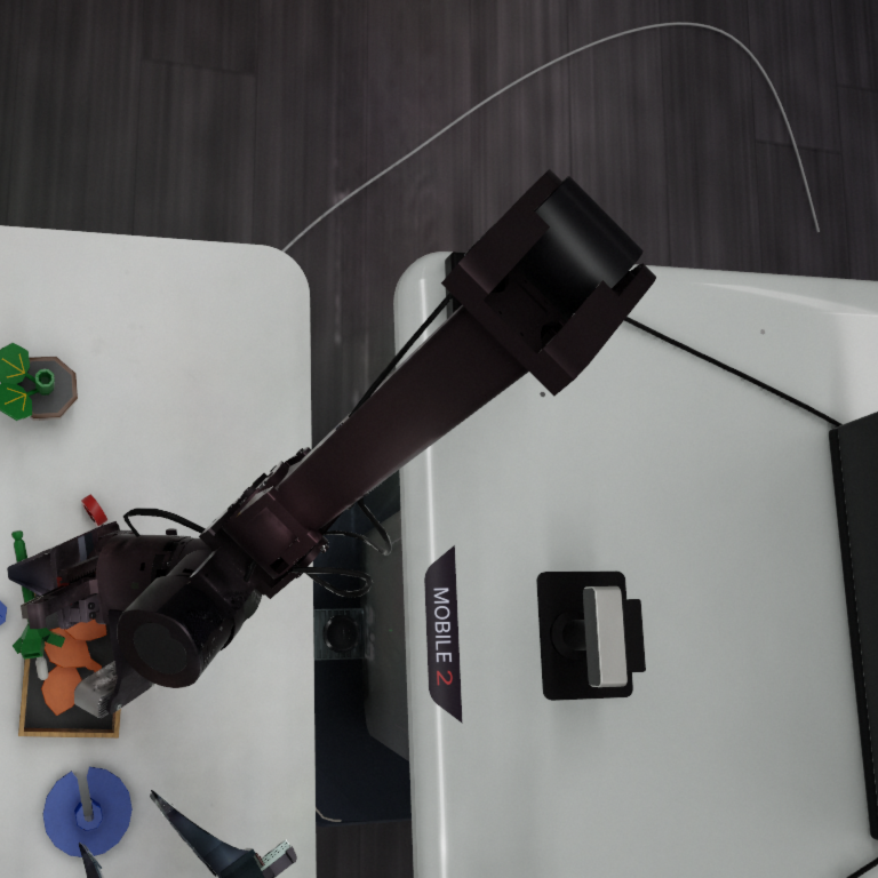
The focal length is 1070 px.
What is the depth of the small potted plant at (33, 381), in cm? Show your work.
Actual span ≈ 6.6 cm
Endpoints: (0, 381), (76, 381)
Span in the image = 76 - 0 = 76 px
Depth = focal length * actual span / span in the image = 1070 * 6.6 / 76 = 92.9 cm
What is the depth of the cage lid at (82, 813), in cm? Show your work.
Actual span ≈ 7.1 cm
Endpoints: (44, 823), (131, 801)
Span in the image = sqrt((131 - 44)^2 + (823 - 801)^2) = 90 px
Depth = focal length * actual span / span in the image = 1070 * 7.1 / 90 = 84.4 cm
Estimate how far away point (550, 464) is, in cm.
96.2
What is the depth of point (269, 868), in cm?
74.3
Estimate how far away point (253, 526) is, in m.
0.674
